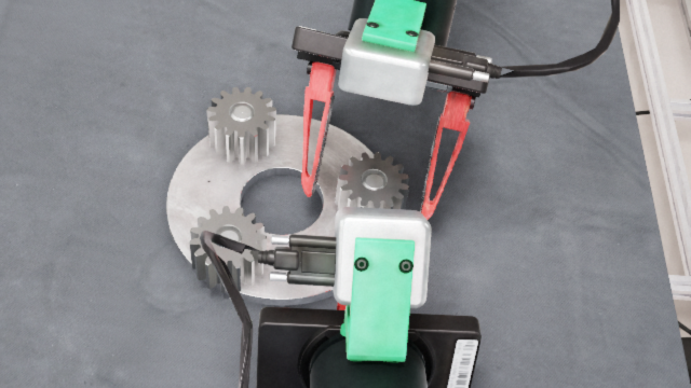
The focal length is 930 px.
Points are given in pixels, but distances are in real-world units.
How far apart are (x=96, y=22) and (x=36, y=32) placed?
41 mm

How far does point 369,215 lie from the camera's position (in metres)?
0.41

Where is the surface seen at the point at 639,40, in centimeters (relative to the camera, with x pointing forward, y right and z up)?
(186.3, 58.9, 30.8)

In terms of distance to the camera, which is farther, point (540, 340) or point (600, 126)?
point (600, 126)

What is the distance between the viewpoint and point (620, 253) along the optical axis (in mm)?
569

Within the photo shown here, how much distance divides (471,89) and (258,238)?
0.466ft

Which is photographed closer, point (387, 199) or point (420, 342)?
point (420, 342)

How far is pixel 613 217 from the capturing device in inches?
23.03

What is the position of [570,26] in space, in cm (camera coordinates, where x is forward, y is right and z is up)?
(68.7, 16.6, 12.4)

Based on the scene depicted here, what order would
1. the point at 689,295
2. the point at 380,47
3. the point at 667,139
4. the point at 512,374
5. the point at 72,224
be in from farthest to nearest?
the point at 667,139 → the point at 689,295 → the point at 72,224 → the point at 512,374 → the point at 380,47

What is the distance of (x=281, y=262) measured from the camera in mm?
415

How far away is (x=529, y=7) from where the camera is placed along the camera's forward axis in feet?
2.29

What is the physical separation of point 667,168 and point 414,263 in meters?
1.37

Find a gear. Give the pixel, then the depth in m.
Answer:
(222, 133), 0.564 m

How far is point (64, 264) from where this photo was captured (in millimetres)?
535

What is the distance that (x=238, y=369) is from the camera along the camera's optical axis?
50.5 centimetres

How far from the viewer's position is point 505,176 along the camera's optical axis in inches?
23.55

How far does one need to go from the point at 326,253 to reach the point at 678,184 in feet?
4.46
